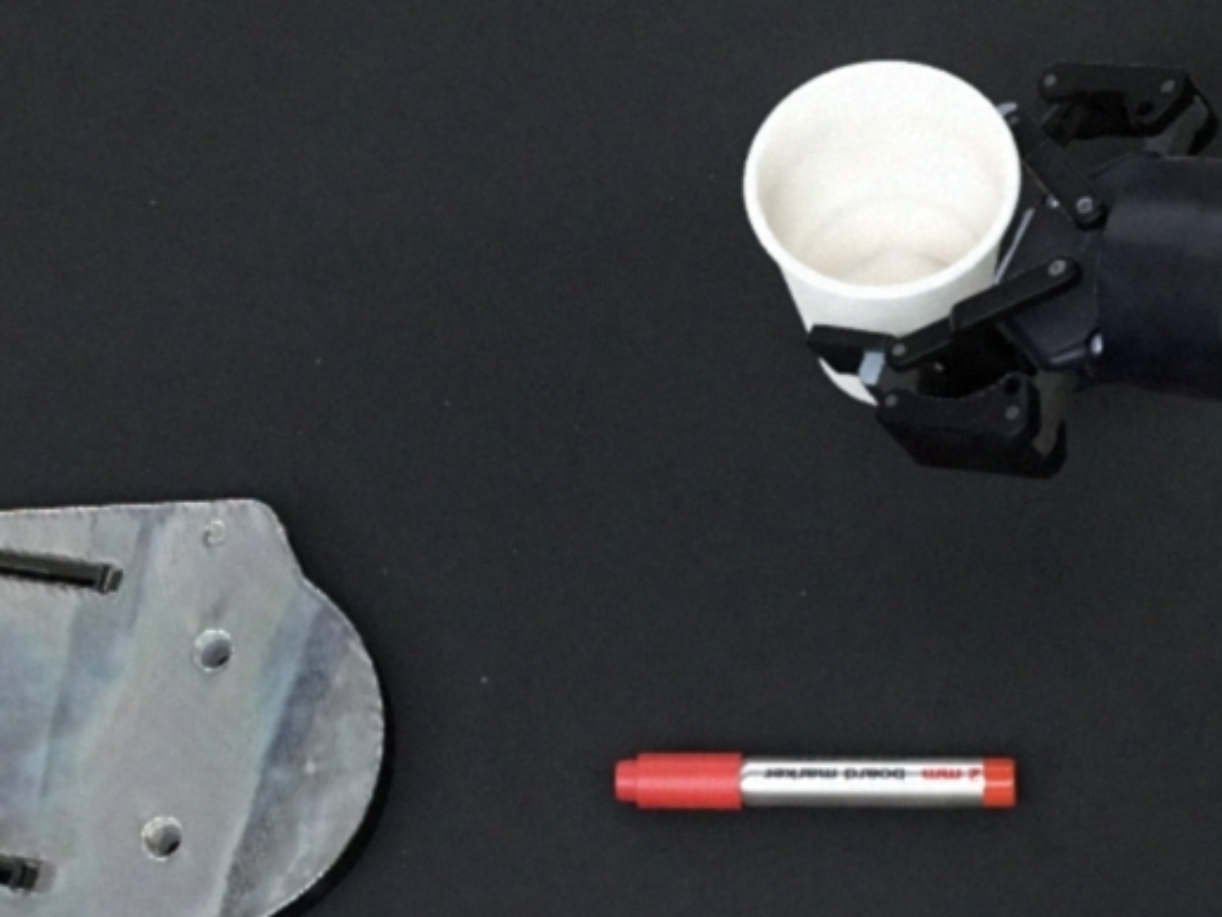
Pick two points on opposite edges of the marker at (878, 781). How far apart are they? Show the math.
Physical size ~ 9.4 cm
Edge pixels: (741, 780), (1013, 783)
Size in the image = sqrt((1013 - 741)**2 + (783 - 780)**2) = 272 px
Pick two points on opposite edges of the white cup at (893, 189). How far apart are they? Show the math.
Physical size ~ 8.8 cm
Edge pixels: (769, 252), (1009, 132)
Size in the image = sqrt((1009 - 769)**2 + (252 - 132)**2) = 268 px
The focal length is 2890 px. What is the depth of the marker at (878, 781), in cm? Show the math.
Distance from the camera = focal length * physical size / size in the image = 2890 * 9.4 / 272 = 99.9 cm
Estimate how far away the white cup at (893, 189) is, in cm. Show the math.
Distance from the camera = focal length * physical size / size in the image = 2890 * 8.8 / 268 = 94.9 cm
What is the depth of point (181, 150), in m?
1.171
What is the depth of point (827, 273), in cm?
103.2
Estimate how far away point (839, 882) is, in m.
1.007
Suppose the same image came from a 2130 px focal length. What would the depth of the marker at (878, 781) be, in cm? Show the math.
Distance from the camera = focal length * physical size / size in the image = 2130 * 9.4 / 272 = 73.6 cm
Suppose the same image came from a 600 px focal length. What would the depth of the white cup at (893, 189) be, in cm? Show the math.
Distance from the camera = focal length * physical size / size in the image = 600 * 8.8 / 268 = 19.7 cm
